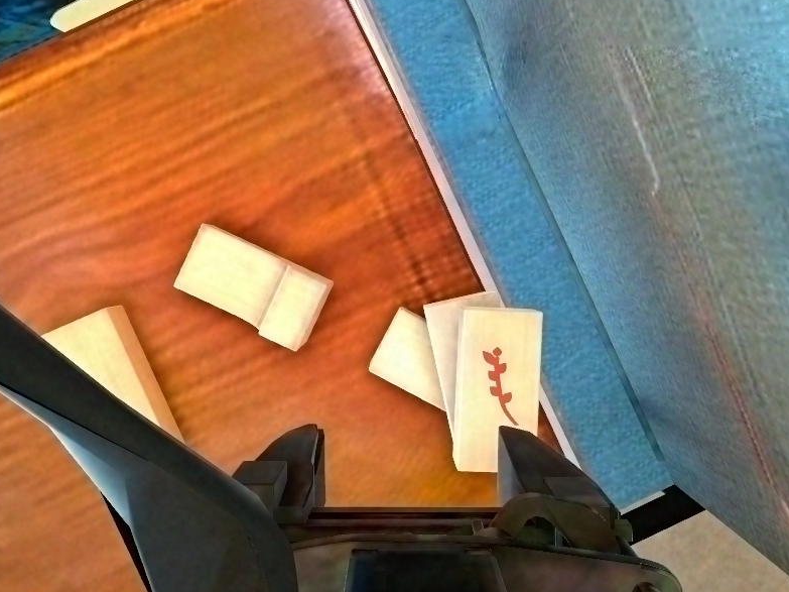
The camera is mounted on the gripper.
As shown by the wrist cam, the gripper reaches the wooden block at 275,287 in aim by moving up.
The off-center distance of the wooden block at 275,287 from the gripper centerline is 5.5cm left.
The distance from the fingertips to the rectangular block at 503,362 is 5.5cm.
